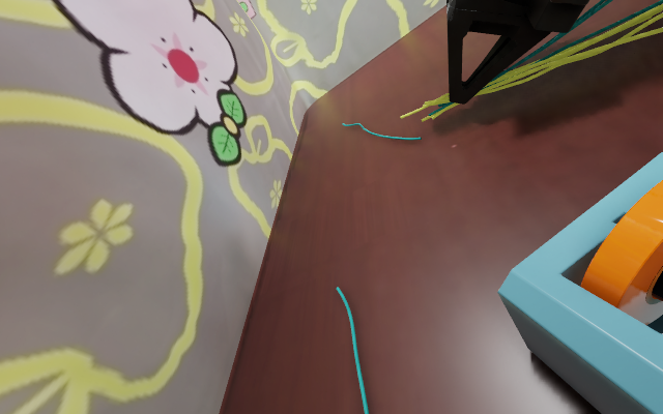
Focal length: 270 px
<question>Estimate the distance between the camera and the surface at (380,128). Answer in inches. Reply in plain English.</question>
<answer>It's roughly 13.4 in from the lens.</answer>
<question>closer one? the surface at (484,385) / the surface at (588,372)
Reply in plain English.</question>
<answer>The nearer one is the surface at (588,372).</answer>
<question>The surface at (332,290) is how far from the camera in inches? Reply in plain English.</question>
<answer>8.5 in.</answer>
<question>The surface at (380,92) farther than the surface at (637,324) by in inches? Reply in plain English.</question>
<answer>13.7 in, approximately.</answer>
